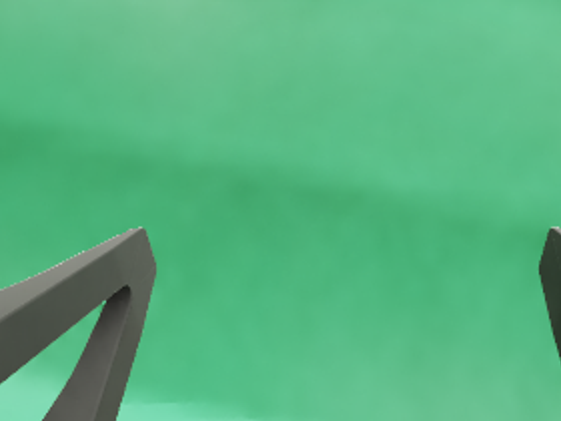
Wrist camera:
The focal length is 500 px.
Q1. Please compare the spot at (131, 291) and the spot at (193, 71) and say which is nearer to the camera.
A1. spot at (131, 291)

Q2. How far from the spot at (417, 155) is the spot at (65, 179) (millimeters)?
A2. 714

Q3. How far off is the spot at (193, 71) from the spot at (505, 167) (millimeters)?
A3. 739

